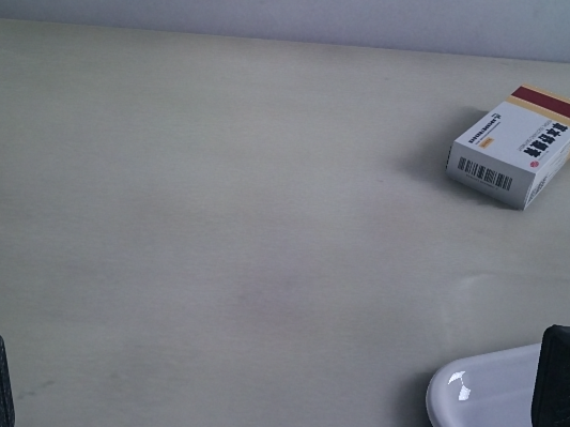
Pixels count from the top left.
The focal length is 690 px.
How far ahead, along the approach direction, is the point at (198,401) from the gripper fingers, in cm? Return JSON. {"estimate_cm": 16.7}
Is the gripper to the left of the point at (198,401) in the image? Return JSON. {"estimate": false}
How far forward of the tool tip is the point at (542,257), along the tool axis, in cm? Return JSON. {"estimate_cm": 28.6}
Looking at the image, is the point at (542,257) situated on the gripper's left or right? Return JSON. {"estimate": "right"}
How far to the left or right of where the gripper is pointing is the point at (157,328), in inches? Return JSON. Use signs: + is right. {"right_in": -2.2}
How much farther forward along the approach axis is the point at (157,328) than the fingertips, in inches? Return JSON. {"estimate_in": 8.3}
